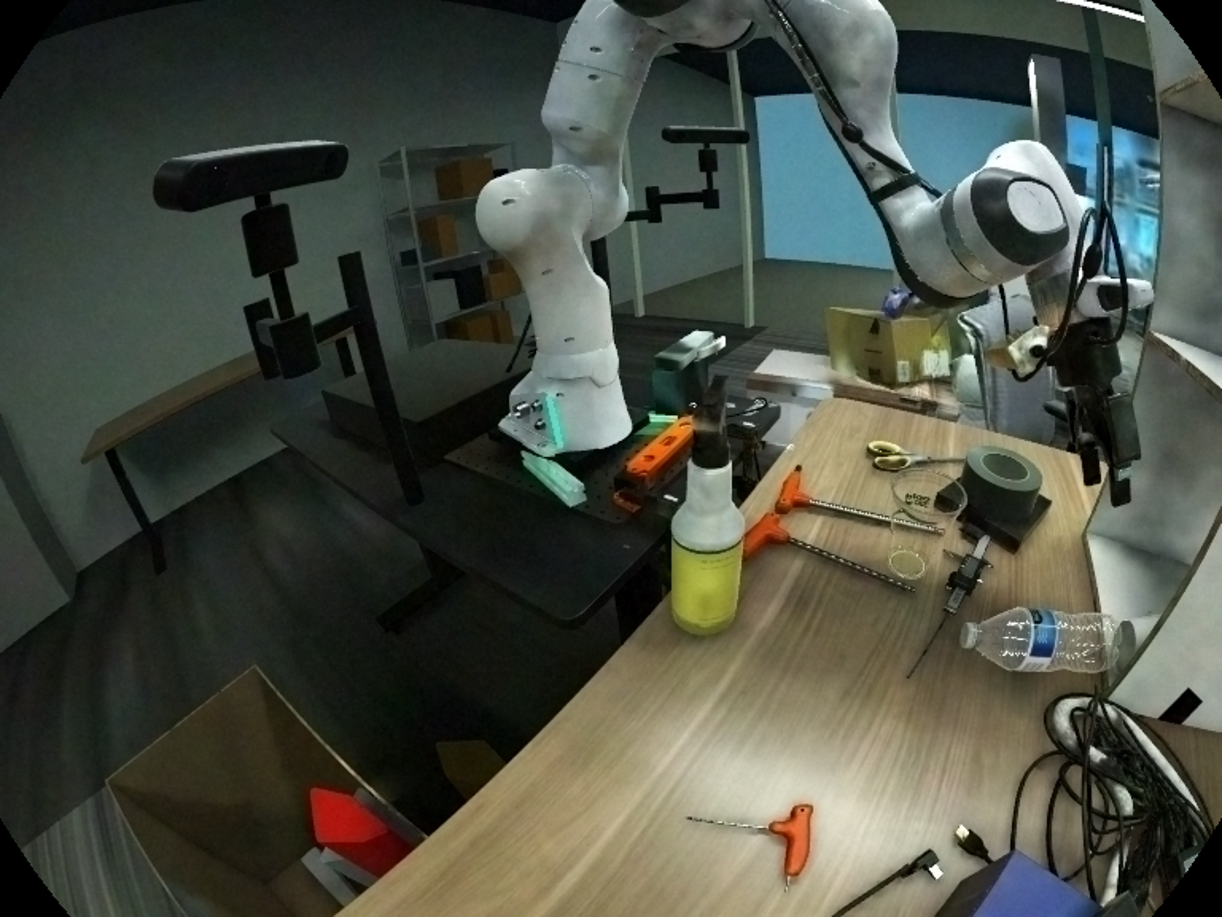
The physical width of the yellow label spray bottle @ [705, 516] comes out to 0.066 m.
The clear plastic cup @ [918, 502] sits 0.509 m from the camera.
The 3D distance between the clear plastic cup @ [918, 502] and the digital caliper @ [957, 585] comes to 0.112 m.
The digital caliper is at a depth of 0.457 m.
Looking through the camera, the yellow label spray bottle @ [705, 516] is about 0.415 m away.
